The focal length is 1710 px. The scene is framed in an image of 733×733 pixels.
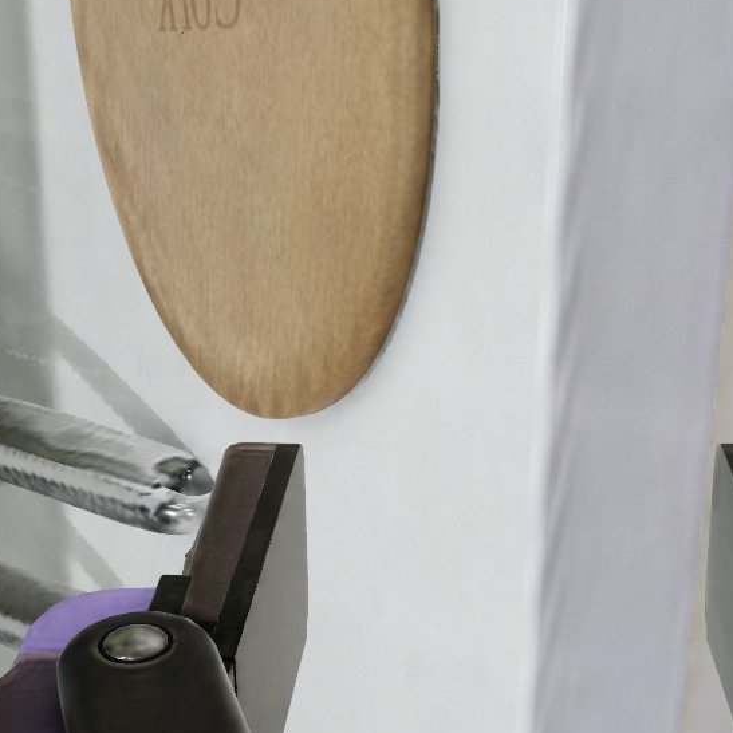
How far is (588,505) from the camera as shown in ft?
0.971

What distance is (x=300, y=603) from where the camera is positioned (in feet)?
0.564

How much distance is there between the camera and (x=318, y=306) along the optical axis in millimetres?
338

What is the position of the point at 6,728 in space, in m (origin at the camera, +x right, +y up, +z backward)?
(-0.027, -0.027, -0.131)

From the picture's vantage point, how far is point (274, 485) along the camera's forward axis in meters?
0.161

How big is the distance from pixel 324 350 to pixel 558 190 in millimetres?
83

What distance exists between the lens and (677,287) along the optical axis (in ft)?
0.941

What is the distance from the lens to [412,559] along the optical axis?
34.0 centimetres

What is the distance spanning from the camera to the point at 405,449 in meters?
0.334

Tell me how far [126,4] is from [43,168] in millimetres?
133

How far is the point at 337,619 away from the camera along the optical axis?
381 mm

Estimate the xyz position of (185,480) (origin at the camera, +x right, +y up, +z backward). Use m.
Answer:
(-0.047, -0.029, -0.444)

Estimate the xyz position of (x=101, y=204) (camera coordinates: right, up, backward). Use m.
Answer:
(-0.074, 0.045, -0.486)

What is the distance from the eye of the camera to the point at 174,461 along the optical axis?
0.448 meters

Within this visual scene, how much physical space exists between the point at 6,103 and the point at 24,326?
0.077 metres
